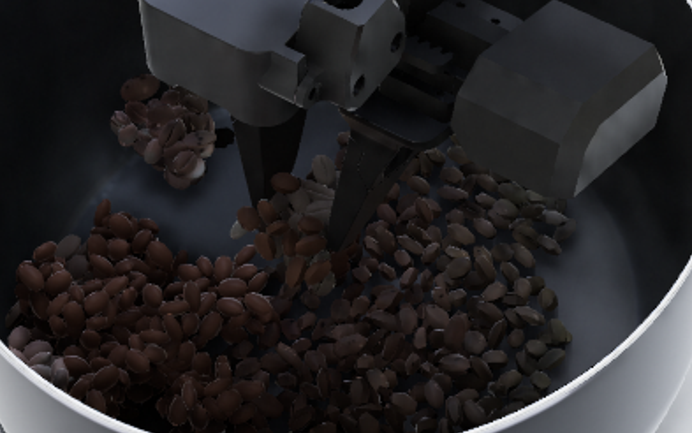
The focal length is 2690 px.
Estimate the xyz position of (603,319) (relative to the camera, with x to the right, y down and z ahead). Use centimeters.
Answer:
(8.4, 3.4, 88.3)

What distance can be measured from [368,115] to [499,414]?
0.420 ft

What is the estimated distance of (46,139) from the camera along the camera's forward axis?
0.913 m

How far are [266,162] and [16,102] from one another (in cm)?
10.7

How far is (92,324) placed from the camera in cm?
85.8

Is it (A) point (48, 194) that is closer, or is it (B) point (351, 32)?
(B) point (351, 32)

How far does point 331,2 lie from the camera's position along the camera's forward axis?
28.48 inches

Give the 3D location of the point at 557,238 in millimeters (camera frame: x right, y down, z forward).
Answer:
(70, 7, 897)

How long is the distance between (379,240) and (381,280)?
1.4 centimetres

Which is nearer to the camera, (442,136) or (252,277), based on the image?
(442,136)

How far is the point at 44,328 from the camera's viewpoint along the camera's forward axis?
865mm

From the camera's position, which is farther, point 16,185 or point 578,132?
point 16,185

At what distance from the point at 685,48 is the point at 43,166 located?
0.224 meters

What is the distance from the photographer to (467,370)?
870 millimetres

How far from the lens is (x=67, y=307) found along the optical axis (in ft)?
2.804

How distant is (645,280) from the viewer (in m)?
0.889

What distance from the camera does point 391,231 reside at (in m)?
0.909
